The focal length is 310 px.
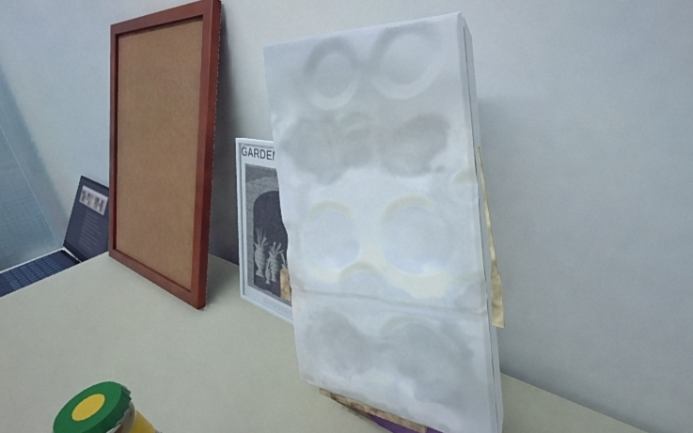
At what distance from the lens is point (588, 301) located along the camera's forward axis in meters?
0.29

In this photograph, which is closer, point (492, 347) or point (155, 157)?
point (492, 347)

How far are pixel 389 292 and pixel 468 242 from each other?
0.236 feet

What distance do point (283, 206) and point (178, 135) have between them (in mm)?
278

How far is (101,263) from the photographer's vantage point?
1.982 ft

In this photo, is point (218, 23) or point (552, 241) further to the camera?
point (218, 23)

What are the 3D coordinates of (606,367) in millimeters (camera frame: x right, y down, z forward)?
(250, 142, 306)

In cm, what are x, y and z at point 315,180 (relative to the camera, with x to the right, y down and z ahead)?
(-2.6, -3.2, 26.8)

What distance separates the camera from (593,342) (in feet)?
0.99

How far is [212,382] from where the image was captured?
1.199ft

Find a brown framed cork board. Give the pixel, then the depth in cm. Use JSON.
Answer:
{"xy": [174, 184], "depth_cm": 47.5}

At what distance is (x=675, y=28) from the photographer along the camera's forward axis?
0.19 metres

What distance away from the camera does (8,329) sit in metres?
0.47

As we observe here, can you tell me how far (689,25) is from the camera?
0.18m

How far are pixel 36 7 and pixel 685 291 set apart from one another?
1216 mm

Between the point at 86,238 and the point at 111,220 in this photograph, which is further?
the point at 86,238

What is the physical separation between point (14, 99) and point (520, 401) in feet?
5.41

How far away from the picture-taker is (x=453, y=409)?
0.23 m
